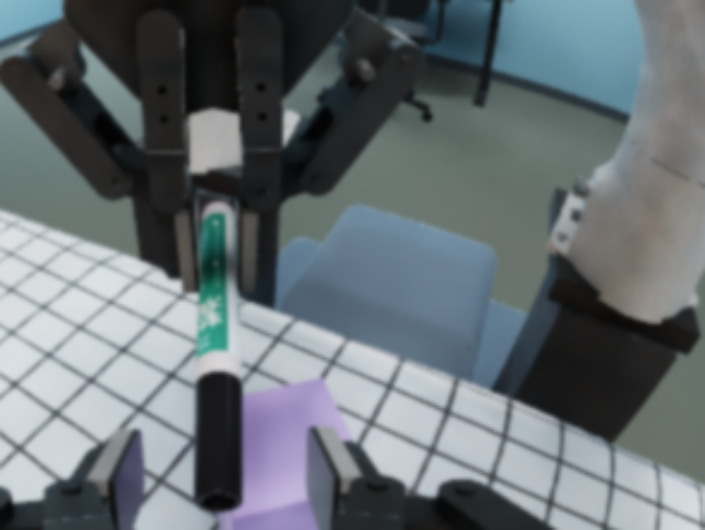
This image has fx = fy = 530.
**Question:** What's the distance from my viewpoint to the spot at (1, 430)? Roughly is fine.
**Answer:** roughly 11 inches

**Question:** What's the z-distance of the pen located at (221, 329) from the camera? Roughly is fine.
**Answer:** roughly 7 inches

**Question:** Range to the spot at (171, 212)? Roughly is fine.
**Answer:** roughly 7 inches

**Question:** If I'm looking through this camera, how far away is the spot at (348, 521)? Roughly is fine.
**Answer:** roughly 3 inches

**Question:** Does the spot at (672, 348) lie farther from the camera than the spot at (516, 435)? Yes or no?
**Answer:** yes

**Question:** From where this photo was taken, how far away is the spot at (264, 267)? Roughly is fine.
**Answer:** roughly 8 inches

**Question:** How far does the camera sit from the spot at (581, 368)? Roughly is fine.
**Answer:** roughly 21 inches

